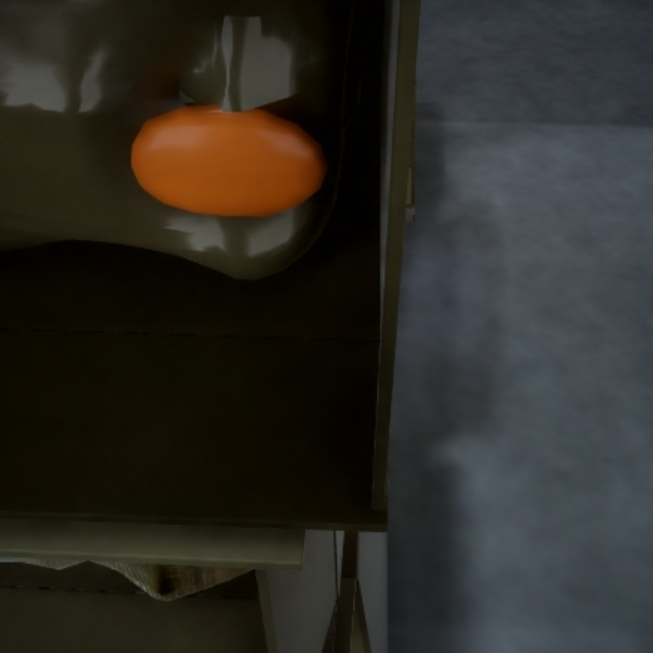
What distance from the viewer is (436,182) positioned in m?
0.58

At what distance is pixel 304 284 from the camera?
7.82 inches

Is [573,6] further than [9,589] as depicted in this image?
Yes

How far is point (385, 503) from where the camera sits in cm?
15.4

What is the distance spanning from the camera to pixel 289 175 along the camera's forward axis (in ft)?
0.55

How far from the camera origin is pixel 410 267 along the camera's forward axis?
516mm

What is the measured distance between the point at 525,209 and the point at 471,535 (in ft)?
0.83

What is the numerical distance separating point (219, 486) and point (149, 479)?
1.3cm

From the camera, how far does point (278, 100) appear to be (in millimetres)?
165

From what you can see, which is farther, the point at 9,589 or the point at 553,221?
the point at 553,221

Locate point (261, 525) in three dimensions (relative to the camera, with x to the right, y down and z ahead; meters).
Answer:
(-0.011, 0.034, 0.152)

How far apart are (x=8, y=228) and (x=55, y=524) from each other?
71mm

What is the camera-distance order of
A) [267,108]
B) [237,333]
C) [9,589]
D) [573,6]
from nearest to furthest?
[267,108] < [237,333] < [9,589] < [573,6]

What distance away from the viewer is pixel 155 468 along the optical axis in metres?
0.16

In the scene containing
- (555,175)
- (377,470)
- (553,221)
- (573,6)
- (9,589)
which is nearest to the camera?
(377,470)

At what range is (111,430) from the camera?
0.546 ft

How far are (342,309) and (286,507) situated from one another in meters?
0.05

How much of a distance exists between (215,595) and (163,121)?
14.1 centimetres

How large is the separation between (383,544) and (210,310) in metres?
0.20

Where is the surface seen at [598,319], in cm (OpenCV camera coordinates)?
(14.9, -0.4, 48.2)

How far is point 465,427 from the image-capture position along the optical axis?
1.396 ft

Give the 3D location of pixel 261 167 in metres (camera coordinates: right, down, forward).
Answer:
(-0.012, -0.030, 0.167)

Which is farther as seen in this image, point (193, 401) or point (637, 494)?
point (637, 494)
